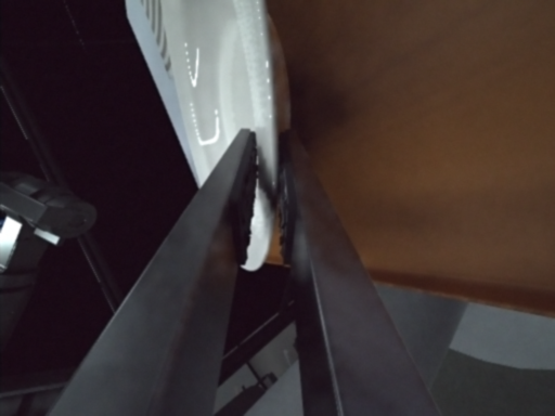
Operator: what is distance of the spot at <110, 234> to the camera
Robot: The spot at <110, 234> sits about 41.9 inches away.
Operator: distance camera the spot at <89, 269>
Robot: It's about 39.8 inches away.
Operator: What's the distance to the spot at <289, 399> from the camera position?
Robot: About 10.1 inches from the camera.
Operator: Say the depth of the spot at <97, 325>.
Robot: The spot at <97, 325> sits about 38.9 inches away.
